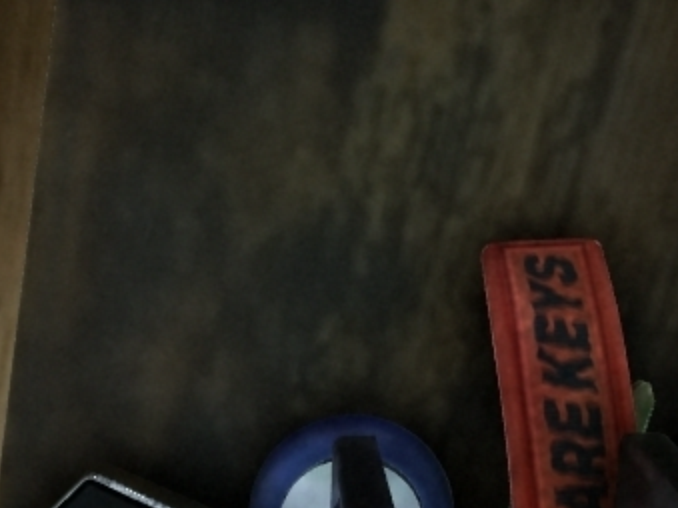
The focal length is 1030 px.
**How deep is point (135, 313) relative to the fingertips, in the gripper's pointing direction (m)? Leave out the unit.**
0.032

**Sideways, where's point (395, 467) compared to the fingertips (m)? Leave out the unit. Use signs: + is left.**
0.014

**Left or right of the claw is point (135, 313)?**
left

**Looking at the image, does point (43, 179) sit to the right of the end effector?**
no

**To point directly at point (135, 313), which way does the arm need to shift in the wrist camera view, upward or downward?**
up

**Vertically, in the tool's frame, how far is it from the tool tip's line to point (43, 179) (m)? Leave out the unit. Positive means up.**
0.044

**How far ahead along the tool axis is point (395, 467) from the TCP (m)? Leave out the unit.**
0.024

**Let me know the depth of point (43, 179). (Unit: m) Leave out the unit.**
0.182

